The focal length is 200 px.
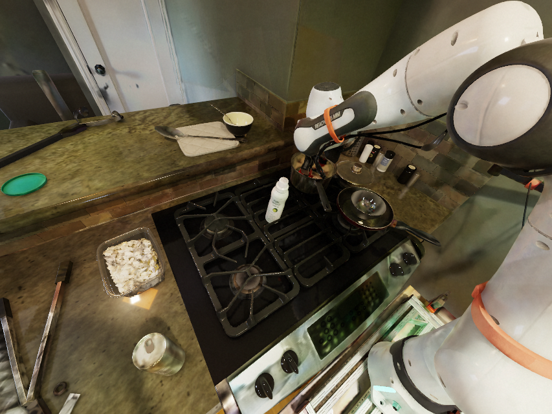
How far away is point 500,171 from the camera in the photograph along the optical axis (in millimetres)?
645

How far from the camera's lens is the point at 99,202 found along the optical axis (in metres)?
0.559

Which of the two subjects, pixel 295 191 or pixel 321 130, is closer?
pixel 321 130

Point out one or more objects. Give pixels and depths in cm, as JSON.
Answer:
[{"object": "stove grate", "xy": [293, 227], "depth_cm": 72.5}, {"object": "green lid", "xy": [29, 184], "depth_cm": 54.5}, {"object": "quilted light mat", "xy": [197, 145], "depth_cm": 73.6}]

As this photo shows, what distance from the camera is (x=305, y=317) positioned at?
1.819ft

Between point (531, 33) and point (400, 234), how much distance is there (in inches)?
26.44

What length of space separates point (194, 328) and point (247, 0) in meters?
1.131

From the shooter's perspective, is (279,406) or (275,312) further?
(279,406)

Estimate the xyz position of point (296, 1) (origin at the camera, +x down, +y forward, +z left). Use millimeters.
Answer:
(-613, 610, -63)

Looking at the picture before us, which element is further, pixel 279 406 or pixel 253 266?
pixel 279 406

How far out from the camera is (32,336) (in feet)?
1.538

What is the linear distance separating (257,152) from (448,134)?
0.771 metres

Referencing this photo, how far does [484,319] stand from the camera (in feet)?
0.832

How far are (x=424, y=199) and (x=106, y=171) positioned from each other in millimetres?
1242

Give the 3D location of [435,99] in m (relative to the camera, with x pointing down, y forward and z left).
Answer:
(-0.155, 0.295, -0.230)

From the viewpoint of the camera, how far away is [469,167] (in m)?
0.807

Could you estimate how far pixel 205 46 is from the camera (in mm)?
1221

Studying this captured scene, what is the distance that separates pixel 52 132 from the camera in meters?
0.710
